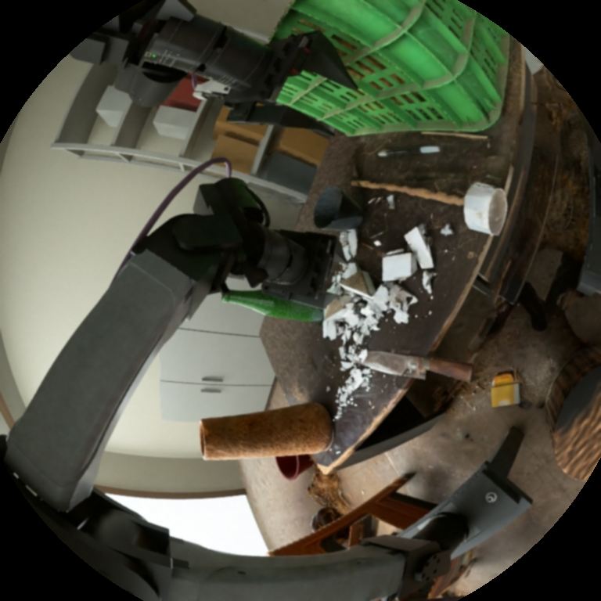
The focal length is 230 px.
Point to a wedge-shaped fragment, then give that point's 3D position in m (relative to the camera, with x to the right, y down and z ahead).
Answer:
[362, 278], at (0.106, -0.038, 0.387)

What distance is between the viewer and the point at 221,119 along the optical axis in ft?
3.152

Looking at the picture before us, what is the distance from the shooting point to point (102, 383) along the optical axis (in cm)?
9.4

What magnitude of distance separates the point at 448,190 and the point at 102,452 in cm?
47.8

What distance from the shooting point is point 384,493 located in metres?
0.548

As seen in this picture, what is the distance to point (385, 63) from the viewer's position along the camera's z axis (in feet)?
0.575

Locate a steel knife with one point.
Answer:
(393, 363)

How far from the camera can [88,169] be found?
37.17 inches

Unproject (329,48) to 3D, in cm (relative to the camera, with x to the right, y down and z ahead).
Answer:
(2.8, -24.2, 12.8)

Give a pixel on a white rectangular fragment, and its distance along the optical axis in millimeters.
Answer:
(422, 246), 299 millimeters

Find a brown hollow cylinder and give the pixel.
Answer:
(292, 429)

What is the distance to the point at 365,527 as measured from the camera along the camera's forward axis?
51.0 cm

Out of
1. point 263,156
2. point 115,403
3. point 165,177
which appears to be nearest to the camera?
point 115,403

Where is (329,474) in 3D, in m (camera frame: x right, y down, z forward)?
(0.151, 0.896, 0.963)

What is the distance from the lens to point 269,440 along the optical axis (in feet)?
1.183

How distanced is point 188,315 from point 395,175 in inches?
16.38

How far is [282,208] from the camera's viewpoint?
168.8 cm

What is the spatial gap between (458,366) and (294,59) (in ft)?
1.210

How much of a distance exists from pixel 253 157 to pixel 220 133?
29.3cm

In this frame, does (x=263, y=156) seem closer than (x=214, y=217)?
No

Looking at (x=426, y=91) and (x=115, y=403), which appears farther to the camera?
(x=426, y=91)
